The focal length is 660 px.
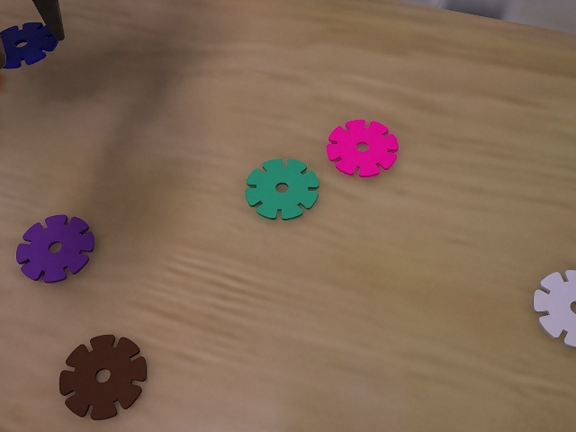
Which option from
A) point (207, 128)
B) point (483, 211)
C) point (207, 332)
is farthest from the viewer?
point (207, 128)

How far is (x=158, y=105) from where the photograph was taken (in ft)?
1.078

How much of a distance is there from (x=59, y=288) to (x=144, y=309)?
38 mm

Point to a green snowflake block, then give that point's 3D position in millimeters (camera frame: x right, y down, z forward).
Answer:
(280,200), at (-3, -7, 291)

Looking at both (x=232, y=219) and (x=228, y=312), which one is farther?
(x=232, y=219)

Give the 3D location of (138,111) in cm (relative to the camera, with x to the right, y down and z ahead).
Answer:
(-7.4, -5.2, 32.7)

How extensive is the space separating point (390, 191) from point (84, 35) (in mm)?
189

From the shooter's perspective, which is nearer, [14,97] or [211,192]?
[211,192]

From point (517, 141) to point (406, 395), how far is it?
0.133 metres

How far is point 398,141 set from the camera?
309mm

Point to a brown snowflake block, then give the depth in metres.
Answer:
(110, 391), 0.248 metres

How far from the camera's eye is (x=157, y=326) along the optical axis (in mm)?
264

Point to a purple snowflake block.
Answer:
[43, 261]

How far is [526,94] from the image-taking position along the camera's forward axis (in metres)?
0.321

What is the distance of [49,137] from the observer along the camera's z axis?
32.1cm

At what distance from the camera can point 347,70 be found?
33.5 centimetres

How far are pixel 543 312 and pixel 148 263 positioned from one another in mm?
161

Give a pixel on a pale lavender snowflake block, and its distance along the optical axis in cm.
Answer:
(566, 297), 26.0 cm

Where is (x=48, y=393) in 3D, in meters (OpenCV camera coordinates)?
(-0.091, 0.067, 0.251)

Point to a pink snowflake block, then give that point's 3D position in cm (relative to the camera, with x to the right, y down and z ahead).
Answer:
(349, 141), at (2.8, -3.4, 30.7)

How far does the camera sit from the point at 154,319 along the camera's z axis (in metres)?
0.266

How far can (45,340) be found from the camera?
0.263 m
